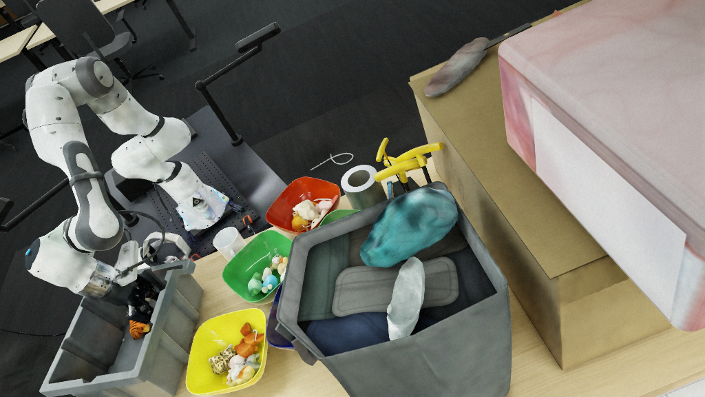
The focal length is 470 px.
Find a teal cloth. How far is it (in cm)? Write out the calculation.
Pixel: (401, 241)
Opposite edges: (360, 252), (453, 199)
Size in the image = sqrt((453 - 360)**2 + (252 - 199)**2) = 107 px
Real size ~ 19.9 cm
Depth = focal length * real size / size in the image = 470 * 19.9 / 107 = 87.4 cm
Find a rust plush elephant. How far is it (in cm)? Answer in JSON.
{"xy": [251, 339], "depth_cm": 114.9}
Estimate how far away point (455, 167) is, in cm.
109.3
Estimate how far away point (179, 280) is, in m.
1.26
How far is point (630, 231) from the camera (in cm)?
56.8
